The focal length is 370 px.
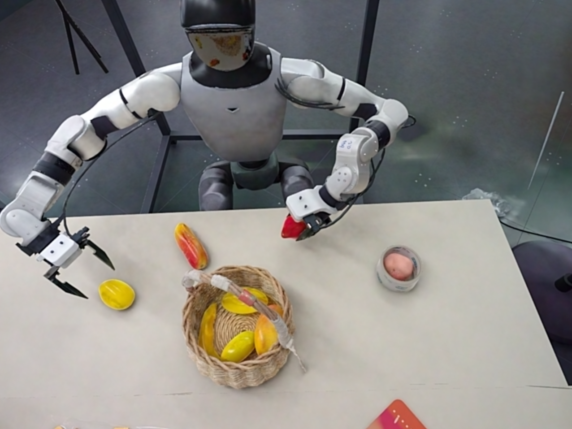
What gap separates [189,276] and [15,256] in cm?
56.1

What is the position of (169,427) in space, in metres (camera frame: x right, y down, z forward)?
(-0.205, 0.374, 0.644)

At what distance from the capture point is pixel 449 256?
0.795 metres

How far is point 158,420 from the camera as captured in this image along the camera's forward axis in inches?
25.60

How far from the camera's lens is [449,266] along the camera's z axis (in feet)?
2.569

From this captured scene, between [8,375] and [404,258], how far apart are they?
80.0 centimetres

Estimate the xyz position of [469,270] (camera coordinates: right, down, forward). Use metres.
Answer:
(0.390, 0.119, 0.776)

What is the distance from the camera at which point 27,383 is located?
69.3 centimetres

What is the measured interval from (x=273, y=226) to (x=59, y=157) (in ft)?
1.470

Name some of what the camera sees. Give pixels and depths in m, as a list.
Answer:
- yellow fruit [113, 290]: 0.732 m
- tape roll [411, 254]: 0.761 m

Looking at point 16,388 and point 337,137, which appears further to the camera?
point 337,137

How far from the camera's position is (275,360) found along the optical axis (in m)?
0.625

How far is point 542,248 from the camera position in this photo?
62.65 inches

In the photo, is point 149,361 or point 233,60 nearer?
point 233,60

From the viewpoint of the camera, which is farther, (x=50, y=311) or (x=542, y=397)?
(x=50, y=311)

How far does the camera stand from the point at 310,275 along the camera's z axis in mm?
785

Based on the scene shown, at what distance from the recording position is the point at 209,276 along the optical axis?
0.517 m

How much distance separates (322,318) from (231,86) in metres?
0.483
